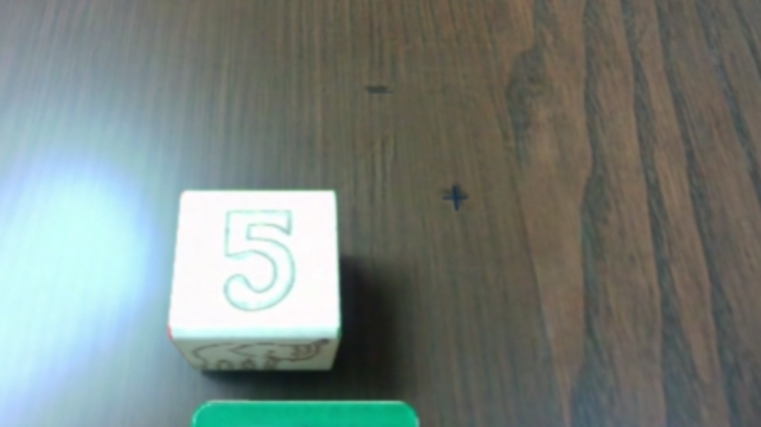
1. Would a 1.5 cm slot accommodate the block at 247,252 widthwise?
No
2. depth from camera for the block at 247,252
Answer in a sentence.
The distance between the lens and the block at 247,252 is 10.2 cm.
